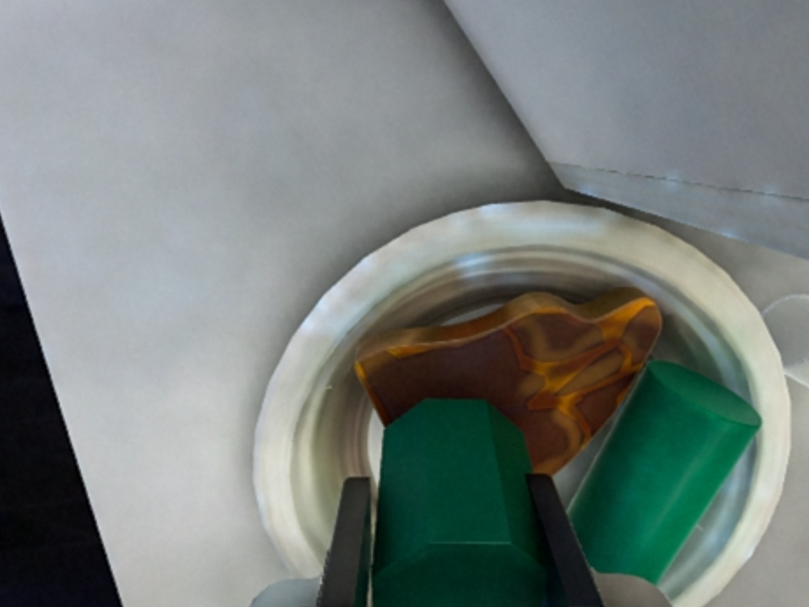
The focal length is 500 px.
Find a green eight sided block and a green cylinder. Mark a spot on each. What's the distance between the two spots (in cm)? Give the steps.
Green eight sided block: at (454, 481), depth ≈ 10.6 cm
Green cylinder: at (702, 419), depth ≈ 12.0 cm
Offset across the image ≈ 6.1 cm
Depth offset = 12.0 − 10.6 = 1.4 cm
Straight-line distance = √(offset across the image² + depth offset²) = √(6.1² + 1.4²) = 6.3 cm
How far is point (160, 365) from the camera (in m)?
0.151
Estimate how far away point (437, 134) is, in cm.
13.4
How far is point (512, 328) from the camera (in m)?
0.129
